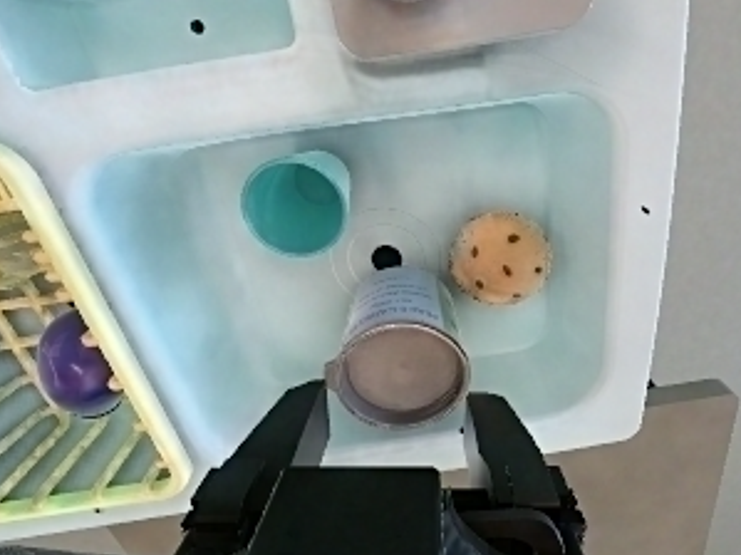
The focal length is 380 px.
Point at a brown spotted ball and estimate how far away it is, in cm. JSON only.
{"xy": [484, 271], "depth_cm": 19.6}
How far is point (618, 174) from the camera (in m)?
0.154
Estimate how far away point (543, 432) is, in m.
0.205
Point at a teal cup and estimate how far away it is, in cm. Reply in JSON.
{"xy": [303, 194], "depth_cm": 20.4}
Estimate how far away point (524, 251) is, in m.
0.192
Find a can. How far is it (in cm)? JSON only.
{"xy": [372, 303], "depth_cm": 19.0}
